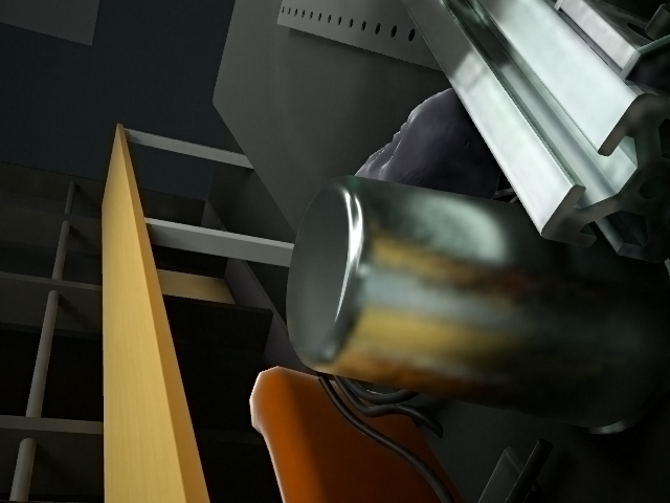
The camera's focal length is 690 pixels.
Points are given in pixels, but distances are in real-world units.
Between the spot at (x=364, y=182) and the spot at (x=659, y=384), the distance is 9.4 centimeters.
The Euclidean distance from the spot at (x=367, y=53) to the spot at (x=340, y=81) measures 4.4 centimeters.
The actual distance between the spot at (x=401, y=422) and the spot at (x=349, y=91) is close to 25.7 centimeters.
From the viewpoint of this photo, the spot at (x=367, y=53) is 43.5 centimeters away.
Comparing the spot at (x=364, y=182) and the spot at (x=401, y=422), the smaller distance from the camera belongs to the spot at (x=364, y=182).
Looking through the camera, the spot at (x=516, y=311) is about 16.6 centimeters away.
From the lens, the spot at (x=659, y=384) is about 18.1 centimeters away.
